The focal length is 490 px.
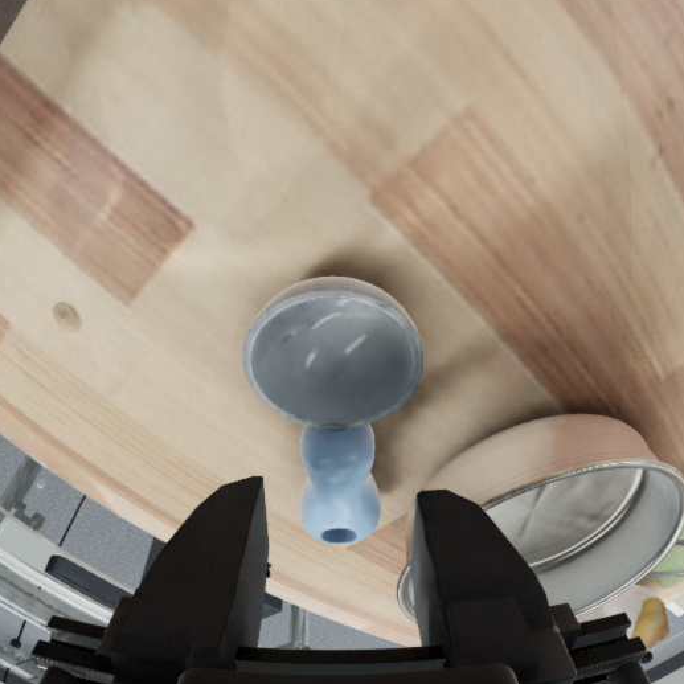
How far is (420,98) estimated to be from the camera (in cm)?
8.8

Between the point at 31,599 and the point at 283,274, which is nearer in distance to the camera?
the point at 283,274

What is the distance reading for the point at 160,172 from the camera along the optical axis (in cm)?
9.4

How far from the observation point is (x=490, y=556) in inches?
2.96

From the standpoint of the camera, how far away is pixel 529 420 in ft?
0.44

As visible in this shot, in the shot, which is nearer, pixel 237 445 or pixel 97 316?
pixel 97 316

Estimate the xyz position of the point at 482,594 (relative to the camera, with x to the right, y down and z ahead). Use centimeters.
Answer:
(2.2, 4.0, 6.7)

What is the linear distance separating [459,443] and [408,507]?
0.03m

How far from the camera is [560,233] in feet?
0.34

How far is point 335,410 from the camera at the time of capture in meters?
0.11

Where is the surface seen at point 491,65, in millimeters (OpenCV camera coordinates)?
(30, -55, 84)

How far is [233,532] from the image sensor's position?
7.8 centimetres

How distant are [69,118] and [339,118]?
59mm

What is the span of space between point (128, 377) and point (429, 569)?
9.0 cm

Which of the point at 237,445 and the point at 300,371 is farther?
the point at 237,445

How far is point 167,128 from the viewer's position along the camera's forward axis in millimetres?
89

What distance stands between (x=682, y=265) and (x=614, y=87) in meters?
0.05
